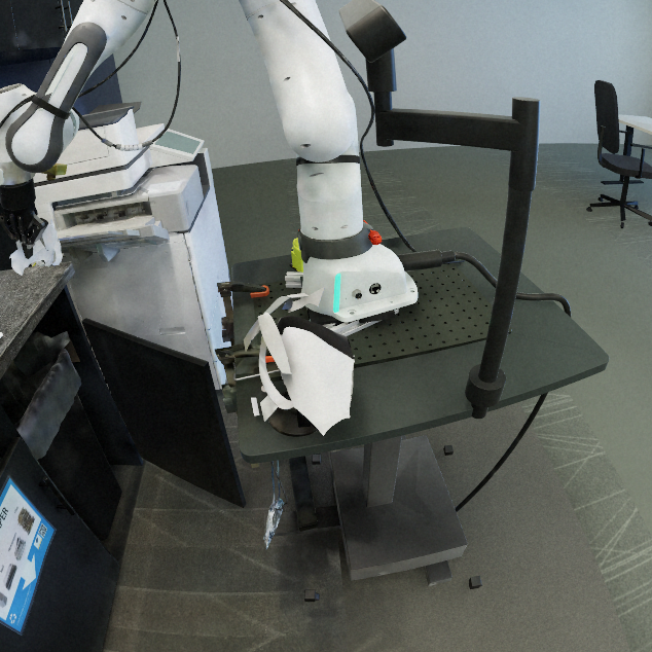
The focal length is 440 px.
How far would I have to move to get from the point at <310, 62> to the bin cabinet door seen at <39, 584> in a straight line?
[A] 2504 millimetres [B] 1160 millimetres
B
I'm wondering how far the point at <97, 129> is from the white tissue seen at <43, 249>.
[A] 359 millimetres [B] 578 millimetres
B
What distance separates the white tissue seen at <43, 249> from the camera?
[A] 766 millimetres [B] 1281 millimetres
A
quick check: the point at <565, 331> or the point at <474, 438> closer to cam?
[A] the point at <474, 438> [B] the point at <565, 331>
B
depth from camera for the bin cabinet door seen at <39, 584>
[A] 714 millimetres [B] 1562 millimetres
A
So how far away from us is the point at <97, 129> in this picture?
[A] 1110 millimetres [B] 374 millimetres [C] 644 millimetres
A
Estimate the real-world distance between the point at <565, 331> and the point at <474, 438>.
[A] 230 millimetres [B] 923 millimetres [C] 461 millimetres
B
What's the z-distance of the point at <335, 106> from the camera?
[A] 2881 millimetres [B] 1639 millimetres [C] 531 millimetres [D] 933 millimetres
C
